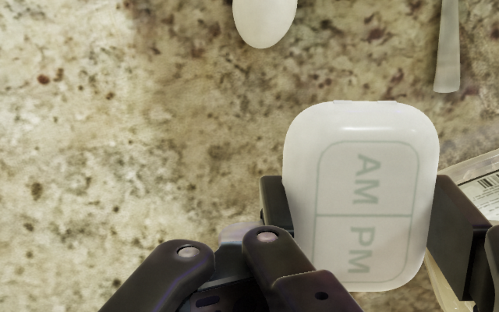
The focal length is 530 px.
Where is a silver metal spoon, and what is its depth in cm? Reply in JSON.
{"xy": [450, 28], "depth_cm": 30.8}
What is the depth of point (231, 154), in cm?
33.7
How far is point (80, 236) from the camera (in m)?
0.353
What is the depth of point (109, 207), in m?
0.347
